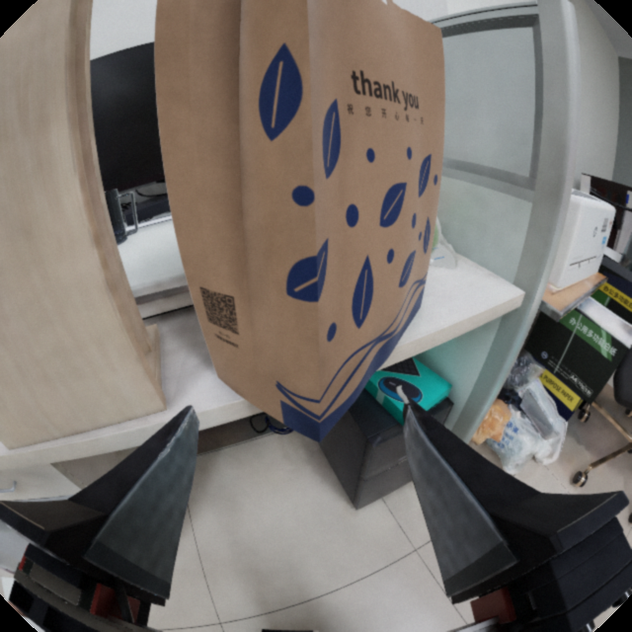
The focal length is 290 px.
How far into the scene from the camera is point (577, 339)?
75.9 centimetres

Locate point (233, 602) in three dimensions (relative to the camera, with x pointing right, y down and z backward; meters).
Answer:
(-0.229, 0.797, -0.500)

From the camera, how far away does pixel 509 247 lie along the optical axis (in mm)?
368

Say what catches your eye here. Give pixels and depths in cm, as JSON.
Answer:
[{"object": "brown paper bag", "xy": [354, 147], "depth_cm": 12.6}]

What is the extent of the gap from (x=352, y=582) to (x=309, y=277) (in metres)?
0.883

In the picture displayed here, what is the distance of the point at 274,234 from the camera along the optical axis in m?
0.119

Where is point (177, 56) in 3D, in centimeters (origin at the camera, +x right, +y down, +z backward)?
(-7.2, -13.4, -9.5)

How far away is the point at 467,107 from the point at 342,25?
404mm

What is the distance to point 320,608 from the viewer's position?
497 mm

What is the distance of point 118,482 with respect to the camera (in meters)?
0.059

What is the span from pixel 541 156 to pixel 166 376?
0.519 meters

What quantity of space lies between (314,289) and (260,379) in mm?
101

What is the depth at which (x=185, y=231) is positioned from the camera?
160mm

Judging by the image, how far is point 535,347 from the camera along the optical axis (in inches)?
37.49

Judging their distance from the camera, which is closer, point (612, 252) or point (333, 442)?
point (333, 442)

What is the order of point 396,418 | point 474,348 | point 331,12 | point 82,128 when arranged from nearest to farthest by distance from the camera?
point 331,12 → point 82,128 → point 474,348 → point 396,418

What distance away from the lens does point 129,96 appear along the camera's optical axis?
15.05 inches

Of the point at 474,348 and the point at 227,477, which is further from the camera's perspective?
the point at 227,477
